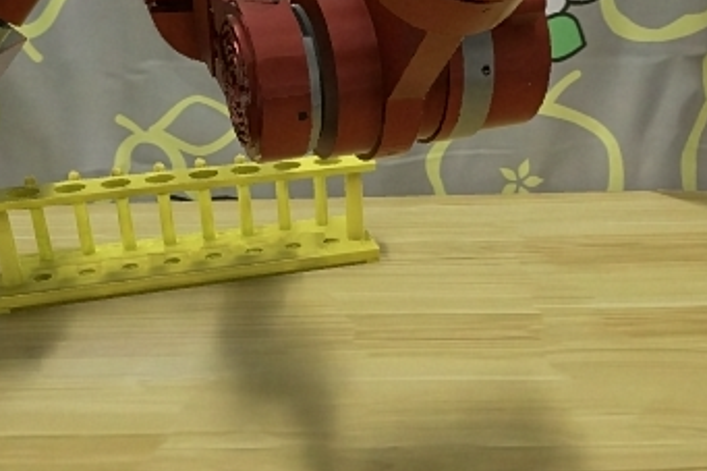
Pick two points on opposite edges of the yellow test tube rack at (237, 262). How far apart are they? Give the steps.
True size ≈ 8.9 cm
Edges: (169, 170), (185, 287)
Apparent size = sqrt((185 - 169)^2 + (287 - 170)^2) = 118 px
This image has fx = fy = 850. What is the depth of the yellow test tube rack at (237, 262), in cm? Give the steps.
Distance from the camera = focal length * true size / apparent size = 850 * 8.9 / 118 = 64.1 cm
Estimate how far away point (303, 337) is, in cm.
56.2
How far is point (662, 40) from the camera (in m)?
0.770
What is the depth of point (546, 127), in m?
0.798
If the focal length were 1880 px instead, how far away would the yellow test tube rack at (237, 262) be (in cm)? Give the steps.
Distance from the camera = focal length * true size / apparent size = 1880 * 8.9 / 118 = 141.8 cm
